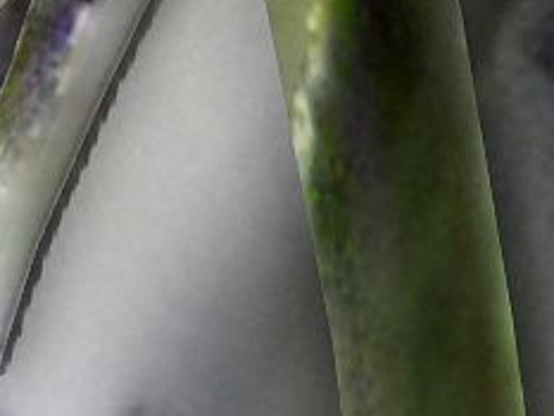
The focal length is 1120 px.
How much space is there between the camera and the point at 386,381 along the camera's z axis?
10.4cm

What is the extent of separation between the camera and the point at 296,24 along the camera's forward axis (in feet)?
0.373

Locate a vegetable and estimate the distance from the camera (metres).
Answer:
(27,179), 0.135 metres

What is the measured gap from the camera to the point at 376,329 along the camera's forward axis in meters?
0.105

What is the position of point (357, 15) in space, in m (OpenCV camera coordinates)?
(0.008, -0.019, 0.110)

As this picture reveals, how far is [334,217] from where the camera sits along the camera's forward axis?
0.109m

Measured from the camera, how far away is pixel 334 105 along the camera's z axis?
0.360ft

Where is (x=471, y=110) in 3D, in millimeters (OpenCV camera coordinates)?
(20, -10, 113)

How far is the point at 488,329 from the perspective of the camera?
10.5cm

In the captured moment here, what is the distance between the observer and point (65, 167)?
0.454ft

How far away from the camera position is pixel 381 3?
110 millimetres
